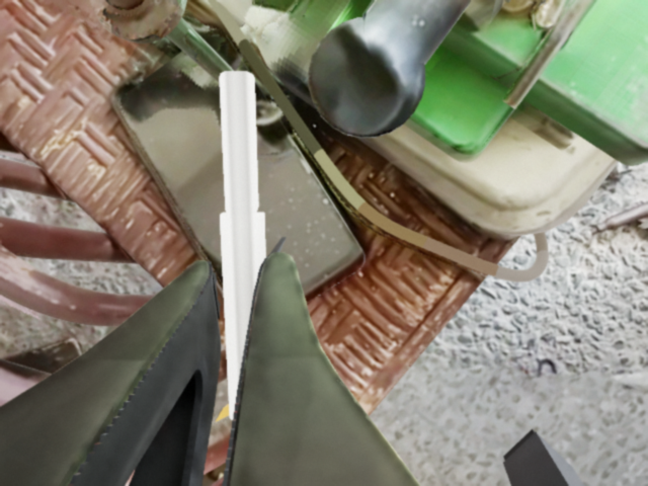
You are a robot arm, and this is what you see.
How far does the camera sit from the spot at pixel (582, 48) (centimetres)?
The distance from the camera to the spot at pixel (582, 48) is 19.0 cm.

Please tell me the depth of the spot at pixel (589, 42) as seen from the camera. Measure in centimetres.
The spot at pixel (589, 42) lies at roughly 18.9 cm from the camera.

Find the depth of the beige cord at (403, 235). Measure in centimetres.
Looking through the camera, the beige cord at (403, 235) is about 27.7 cm away.

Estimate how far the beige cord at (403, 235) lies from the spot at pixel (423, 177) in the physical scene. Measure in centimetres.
The direct distance between the spot at pixel (423, 177) and the beige cord at (403, 235) works out to 3.3 cm.

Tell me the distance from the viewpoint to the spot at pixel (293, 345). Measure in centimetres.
In camera coordinates, the spot at pixel (293, 345) has a depth of 6.0 cm.

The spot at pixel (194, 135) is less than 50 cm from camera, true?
yes

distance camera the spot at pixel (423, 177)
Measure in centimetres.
The distance from the camera to the spot at pixel (423, 177) is 26.0 cm.

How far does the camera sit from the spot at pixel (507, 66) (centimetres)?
Measured from the camera, the spot at pixel (507, 66) is 19.8 cm away.

